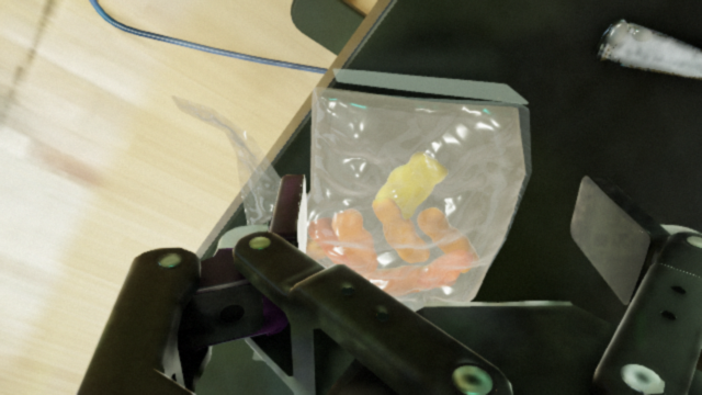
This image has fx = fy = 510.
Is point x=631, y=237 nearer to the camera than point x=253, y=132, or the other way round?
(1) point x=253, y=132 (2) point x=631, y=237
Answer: 2
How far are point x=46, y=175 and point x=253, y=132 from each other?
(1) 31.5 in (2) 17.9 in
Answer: 2
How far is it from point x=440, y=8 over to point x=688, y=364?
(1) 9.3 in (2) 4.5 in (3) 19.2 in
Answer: 2
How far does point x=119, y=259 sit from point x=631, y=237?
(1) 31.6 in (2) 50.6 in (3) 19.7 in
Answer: 2
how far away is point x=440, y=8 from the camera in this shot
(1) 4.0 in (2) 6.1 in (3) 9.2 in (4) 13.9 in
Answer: 2
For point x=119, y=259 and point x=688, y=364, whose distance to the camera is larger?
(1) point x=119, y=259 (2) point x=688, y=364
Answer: 1
